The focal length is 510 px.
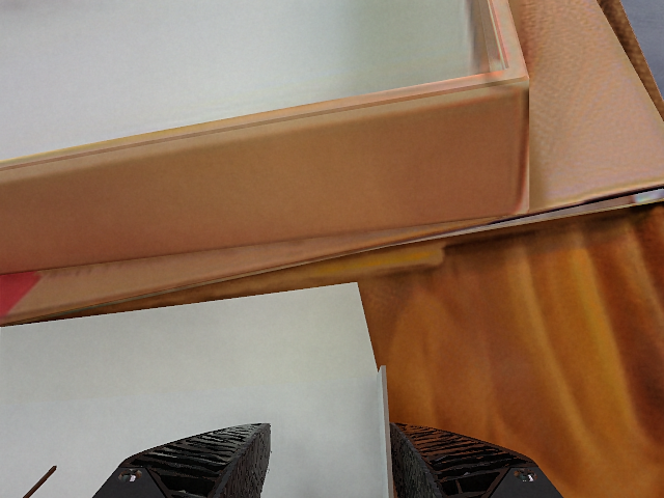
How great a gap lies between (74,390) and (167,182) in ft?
0.322

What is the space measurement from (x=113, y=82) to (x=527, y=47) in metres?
0.224

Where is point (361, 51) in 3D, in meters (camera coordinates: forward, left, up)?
(0.244, -0.014, 0.095)

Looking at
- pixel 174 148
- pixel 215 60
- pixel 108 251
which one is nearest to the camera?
pixel 174 148

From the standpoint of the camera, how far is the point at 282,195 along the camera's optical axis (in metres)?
0.185

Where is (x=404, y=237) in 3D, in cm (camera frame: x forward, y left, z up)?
(19.3, -2.8, 0.5)

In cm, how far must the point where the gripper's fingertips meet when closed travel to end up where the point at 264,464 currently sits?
2.4

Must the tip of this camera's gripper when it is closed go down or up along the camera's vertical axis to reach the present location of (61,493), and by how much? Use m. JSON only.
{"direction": "down", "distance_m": 0.032}

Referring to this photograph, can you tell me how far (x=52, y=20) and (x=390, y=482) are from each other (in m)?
0.373

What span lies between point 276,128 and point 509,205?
8.6 cm

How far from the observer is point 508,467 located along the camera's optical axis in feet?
0.372

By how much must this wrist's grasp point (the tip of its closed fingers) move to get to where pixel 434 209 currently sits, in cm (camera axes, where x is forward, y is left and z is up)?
(2.0, -3.8, 7.5)

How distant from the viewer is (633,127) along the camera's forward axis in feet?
0.608

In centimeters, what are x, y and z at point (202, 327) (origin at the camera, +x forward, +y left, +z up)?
(20.2, 5.2, -3.1)

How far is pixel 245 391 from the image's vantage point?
0.187 meters

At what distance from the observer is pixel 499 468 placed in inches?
4.42

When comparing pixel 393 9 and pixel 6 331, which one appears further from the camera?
pixel 393 9

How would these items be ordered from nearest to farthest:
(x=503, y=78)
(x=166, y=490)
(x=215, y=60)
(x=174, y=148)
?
1. (x=166, y=490)
2. (x=503, y=78)
3. (x=174, y=148)
4. (x=215, y=60)

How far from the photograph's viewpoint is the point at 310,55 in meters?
0.253

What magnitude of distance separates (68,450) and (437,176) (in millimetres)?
175

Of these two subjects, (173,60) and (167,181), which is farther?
(173,60)

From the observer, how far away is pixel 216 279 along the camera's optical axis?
8.30 inches

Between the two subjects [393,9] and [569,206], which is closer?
[569,206]

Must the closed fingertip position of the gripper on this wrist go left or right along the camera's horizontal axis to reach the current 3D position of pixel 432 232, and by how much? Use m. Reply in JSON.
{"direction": "right", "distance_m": 0.039}

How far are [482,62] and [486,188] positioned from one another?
0.249 feet

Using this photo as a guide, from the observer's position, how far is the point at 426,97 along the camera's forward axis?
145mm

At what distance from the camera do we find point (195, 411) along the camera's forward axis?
19.0 centimetres
